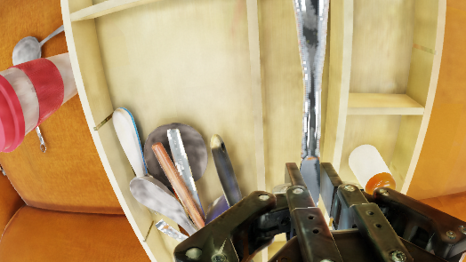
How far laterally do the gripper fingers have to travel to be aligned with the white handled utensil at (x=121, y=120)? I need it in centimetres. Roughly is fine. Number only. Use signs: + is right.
-16

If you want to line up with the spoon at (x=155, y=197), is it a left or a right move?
left

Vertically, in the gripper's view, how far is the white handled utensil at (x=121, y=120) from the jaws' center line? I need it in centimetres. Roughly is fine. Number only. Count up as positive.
3

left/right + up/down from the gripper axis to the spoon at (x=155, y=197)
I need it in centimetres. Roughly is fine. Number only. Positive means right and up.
[-14, -6]

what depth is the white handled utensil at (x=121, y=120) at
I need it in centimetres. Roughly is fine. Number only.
20

